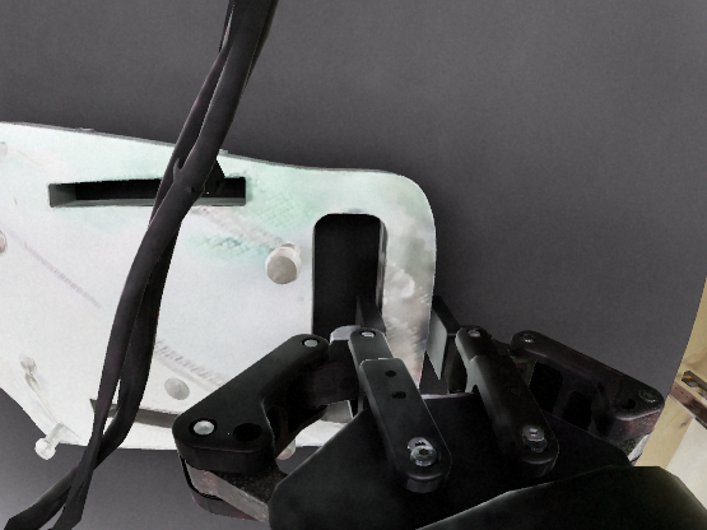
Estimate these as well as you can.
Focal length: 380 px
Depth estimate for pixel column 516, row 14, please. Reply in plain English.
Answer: Close to 13.6 cm.
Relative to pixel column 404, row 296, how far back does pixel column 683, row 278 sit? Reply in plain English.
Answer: Around 3.4 cm deeper.
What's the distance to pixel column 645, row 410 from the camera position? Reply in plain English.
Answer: I'd estimate 7.6 cm.
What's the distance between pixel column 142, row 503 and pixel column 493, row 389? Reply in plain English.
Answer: I get 27.4 cm.
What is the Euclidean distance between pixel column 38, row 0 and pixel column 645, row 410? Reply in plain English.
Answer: Approximately 30.4 cm.
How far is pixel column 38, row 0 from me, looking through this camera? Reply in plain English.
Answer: About 11.4 cm from the camera.
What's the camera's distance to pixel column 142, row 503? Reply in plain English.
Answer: Pixel column 142, row 503 sits about 21.4 cm away.
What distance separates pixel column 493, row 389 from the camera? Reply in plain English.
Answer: It's 8.6 cm away.
